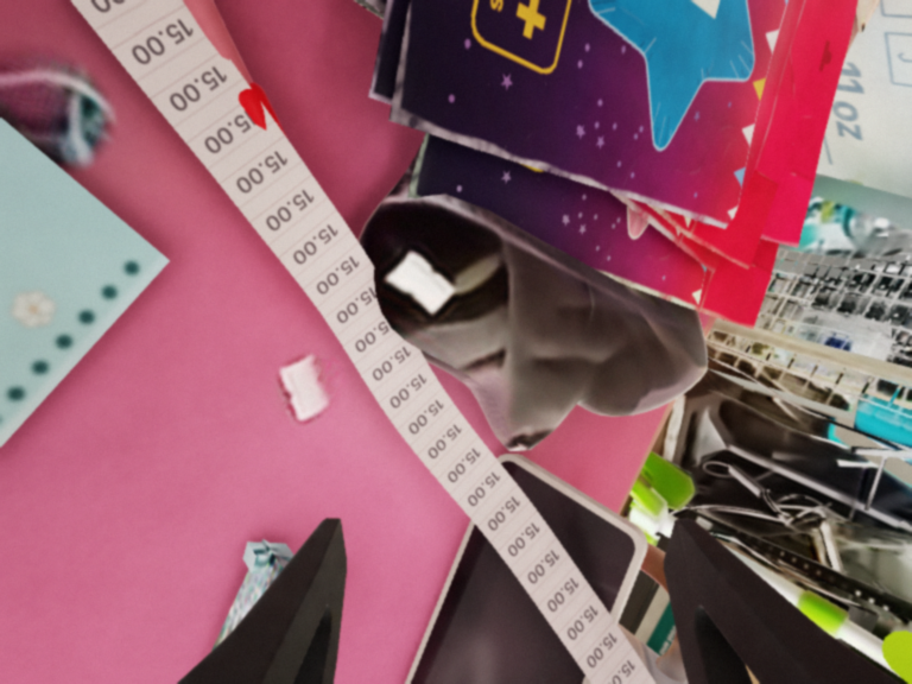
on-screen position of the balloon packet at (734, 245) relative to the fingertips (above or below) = above
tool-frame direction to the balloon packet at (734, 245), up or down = down
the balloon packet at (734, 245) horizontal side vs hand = right
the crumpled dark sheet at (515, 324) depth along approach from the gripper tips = 106 mm
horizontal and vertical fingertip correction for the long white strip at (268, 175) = left 60 mm and up 48 mm
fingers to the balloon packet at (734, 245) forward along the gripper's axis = 181 mm
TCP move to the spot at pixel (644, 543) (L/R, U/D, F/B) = right 64 mm, down 95 mm and forward 77 mm
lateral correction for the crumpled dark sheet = right
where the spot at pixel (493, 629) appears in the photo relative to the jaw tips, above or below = below
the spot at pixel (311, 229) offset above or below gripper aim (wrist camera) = up 32 mm
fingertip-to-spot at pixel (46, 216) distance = 129 mm
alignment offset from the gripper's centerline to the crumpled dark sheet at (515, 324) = right 12 mm and down 13 mm
